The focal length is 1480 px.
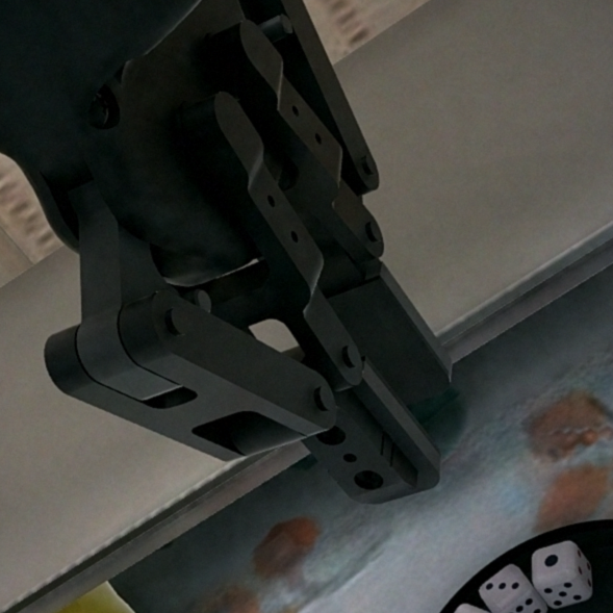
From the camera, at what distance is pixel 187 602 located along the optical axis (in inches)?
17.49

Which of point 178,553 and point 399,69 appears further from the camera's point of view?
point 399,69

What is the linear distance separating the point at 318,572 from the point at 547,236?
0.379 ft

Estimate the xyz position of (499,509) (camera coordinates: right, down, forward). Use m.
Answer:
(0.052, 0.055, 0.399)

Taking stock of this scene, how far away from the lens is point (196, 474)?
40.6 cm

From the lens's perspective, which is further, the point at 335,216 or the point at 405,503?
the point at 405,503

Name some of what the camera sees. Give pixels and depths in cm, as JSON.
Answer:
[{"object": "die", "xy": [570, 576], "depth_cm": 34.8}]

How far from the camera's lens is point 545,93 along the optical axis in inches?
17.78

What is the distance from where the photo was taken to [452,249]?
41.6cm

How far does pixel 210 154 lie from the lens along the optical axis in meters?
0.278

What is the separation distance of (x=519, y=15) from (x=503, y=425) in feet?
0.509

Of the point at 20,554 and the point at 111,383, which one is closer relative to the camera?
the point at 111,383

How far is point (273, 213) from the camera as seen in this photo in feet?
0.944

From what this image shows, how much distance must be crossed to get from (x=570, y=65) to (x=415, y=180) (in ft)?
0.195

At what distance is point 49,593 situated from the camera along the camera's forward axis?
412 millimetres

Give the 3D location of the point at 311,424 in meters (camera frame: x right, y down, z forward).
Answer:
(0.001, 0.023, 0.285)

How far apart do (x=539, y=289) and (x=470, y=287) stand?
0.019m

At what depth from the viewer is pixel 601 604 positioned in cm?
35.0
